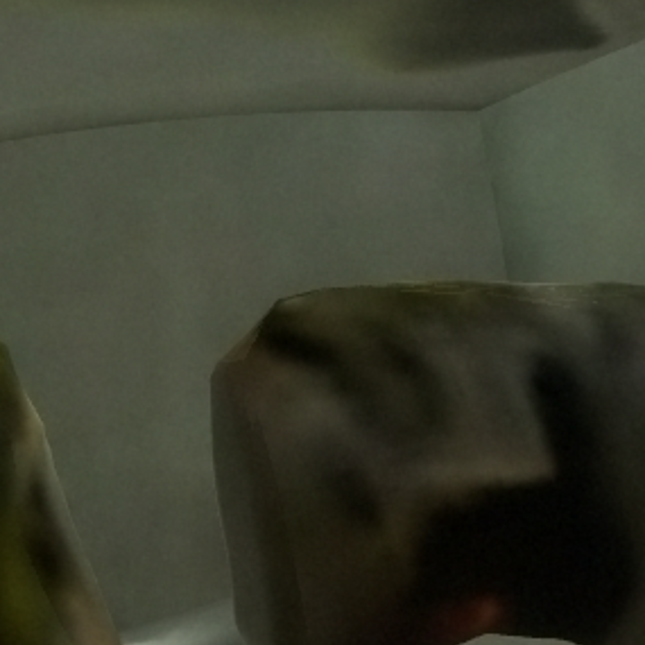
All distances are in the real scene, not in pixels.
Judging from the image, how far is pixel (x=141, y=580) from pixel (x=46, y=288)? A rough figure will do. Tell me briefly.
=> distance from pixel (x=141, y=580) to pixel (x=46, y=288) is roughly 13 cm
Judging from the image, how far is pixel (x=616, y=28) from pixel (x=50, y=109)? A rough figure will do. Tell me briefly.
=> distance from pixel (x=616, y=28) to pixel (x=50, y=109) is roughly 23 cm
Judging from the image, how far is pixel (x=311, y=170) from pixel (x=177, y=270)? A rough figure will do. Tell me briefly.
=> distance from pixel (x=311, y=170) to pixel (x=177, y=270) is roughly 8 cm
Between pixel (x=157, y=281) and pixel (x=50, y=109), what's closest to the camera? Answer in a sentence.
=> Of pixel (x=50, y=109) and pixel (x=157, y=281), the one nearer the lens is pixel (x=50, y=109).
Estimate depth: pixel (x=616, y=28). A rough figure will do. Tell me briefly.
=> Pixel (x=616, y=28) appears at a camera distance of 26 cm.
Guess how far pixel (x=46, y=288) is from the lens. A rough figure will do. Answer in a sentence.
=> In this image, the depth of pixel (x=46, y=288) is roughly 28 cm.
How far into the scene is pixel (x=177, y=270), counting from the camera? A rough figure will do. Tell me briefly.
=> Pixel (x=177, y=270) is at a depth of 31 cm.
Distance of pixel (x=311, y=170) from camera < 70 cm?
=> Yes.
